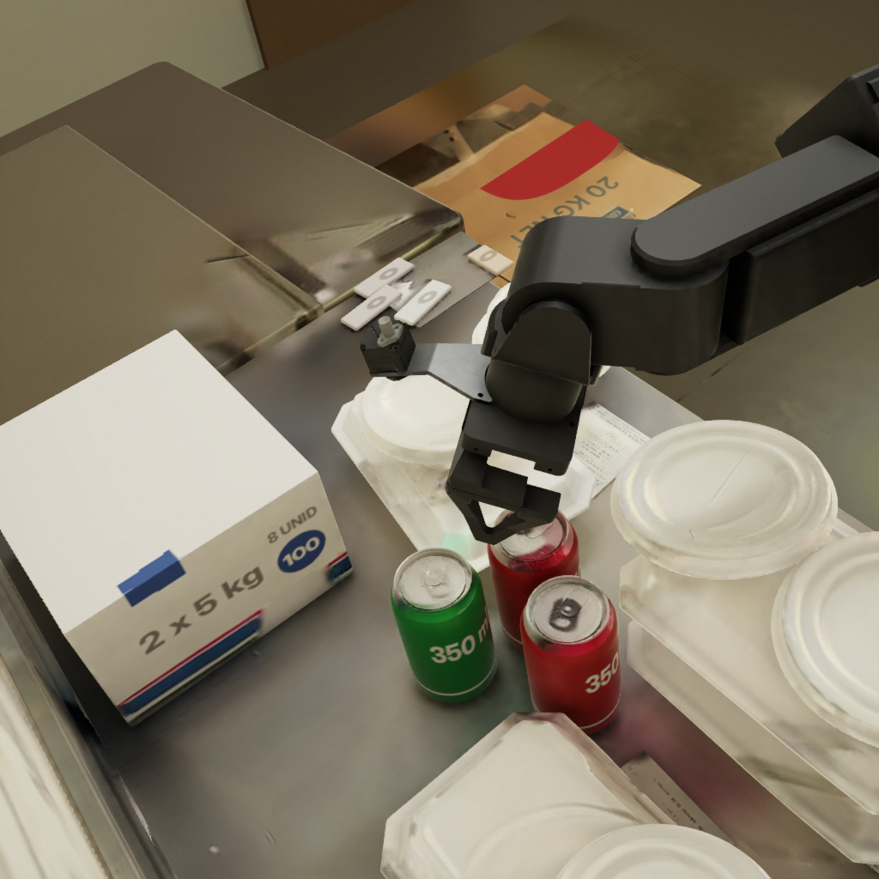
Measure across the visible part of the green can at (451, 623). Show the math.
Real size ~ 6.5 cm
Opposite edges: (400, 636), (488, 614)
Size in pixels = sqrt((488 - 400)**2 + (636 - 614)**2) = 91 px
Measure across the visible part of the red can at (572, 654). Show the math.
Real size ~ 6.4 cm
Opposite edges: (524, 656), (619, 653)
Size in pixels = sqrt((619 - 524)**2 + (656 - 653)**2) = 95 px
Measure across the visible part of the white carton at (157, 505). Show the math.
Real size ~ 27.9 cm
Opposite edges: (73, 385), (253, 642)
Size in pixels = sqrt((253 - 73)**2 + (642 - 385)**2) = 314 px
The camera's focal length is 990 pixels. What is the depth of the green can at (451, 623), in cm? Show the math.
Distance = focal length * real size / size in pixels = 990 * 6.5 / 91 = 70.7 cm
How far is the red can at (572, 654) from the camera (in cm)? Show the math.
Distance = focal length * real size / size in pixels = 990 * 6.4 / 95 = 66.7 cm
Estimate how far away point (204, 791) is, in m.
0.738
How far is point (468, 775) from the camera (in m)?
0.630
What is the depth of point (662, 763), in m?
0.701
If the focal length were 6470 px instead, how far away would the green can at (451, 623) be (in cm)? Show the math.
Distance = focal length * real size / size in pixels = 6470 * 6.5 / 91 = 462.1 cm
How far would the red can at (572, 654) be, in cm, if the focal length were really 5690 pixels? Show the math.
Distance = focal length * real size / size in pixels = 5690 * 6.4 / 95 = 383.3 cm
